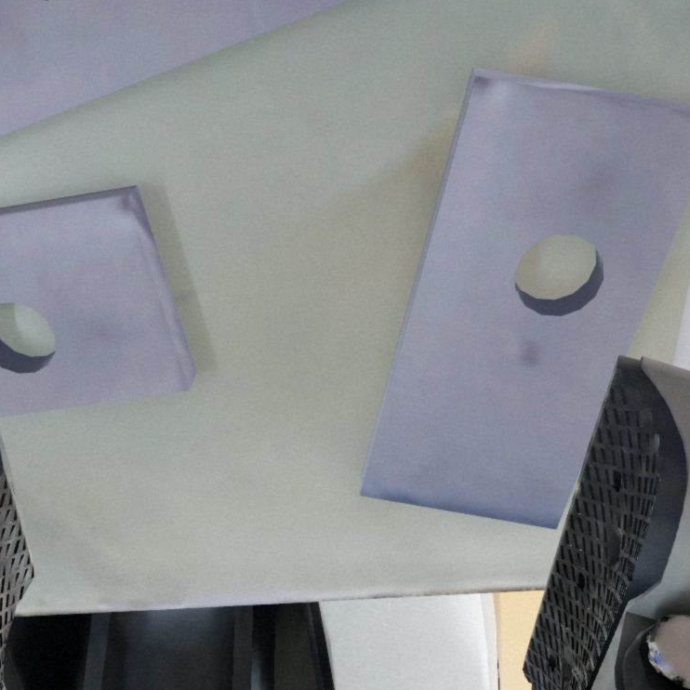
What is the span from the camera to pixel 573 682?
0.11 metres

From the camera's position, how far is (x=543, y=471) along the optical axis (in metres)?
0.23

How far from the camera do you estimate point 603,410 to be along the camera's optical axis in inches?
4.07

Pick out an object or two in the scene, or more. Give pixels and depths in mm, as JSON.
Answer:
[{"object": "rectangular plate", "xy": [520, 408], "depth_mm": 218}]

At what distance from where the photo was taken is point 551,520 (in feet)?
0.76

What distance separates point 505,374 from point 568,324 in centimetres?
1.8

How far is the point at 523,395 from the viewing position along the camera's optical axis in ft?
0.71

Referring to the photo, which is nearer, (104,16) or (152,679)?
(104,16)

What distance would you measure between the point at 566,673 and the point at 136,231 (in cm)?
13.1

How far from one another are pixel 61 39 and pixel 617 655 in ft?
0.52

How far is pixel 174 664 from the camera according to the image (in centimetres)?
85.8

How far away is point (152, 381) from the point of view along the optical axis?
0.22m

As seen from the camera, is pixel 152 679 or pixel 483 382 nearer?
pixel 483 382

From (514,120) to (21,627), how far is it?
0.80 m

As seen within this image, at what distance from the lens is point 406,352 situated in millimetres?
213

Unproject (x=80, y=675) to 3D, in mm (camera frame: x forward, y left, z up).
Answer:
(941, 281, -351)

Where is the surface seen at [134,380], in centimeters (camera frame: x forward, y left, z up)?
(21.9, 5.1, -0.9)
